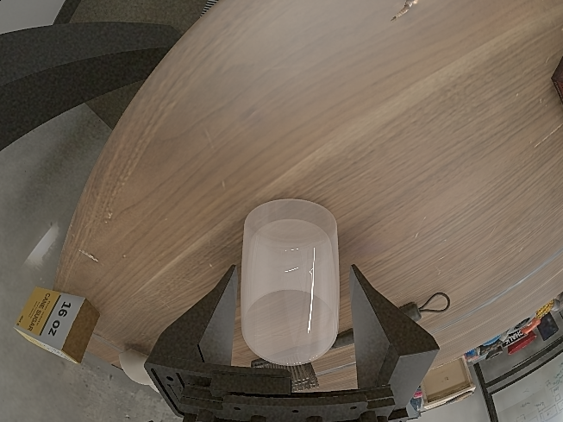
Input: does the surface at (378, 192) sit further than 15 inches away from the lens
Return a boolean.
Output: False
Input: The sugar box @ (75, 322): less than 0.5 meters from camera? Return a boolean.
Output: True
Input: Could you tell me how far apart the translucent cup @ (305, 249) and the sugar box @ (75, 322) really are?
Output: Just about 361 millimeters.
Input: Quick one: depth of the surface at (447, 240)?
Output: Maybe 198 millimeters.
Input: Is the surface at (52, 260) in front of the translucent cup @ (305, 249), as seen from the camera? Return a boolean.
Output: False
